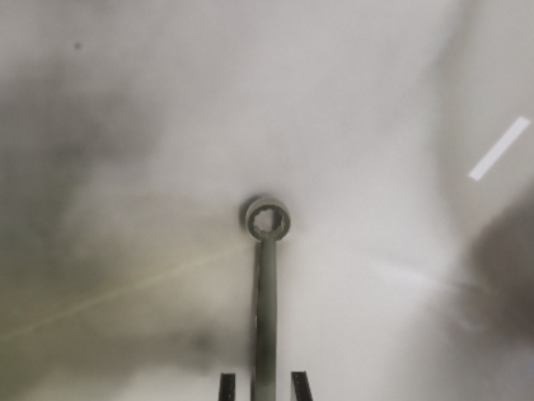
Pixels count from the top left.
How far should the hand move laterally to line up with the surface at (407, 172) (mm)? Right 69 millimetres
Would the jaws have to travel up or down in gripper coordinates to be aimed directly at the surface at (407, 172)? Up
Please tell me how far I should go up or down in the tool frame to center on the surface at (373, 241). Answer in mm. Up 65 millimetres
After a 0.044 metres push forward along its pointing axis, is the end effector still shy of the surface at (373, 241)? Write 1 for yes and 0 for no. 0
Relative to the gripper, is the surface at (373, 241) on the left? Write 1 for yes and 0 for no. 0
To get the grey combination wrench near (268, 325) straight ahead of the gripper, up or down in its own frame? Up
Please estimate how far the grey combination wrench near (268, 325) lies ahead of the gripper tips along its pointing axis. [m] About 0.019 metres
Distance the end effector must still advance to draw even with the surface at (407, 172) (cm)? About 2.6 centimetres
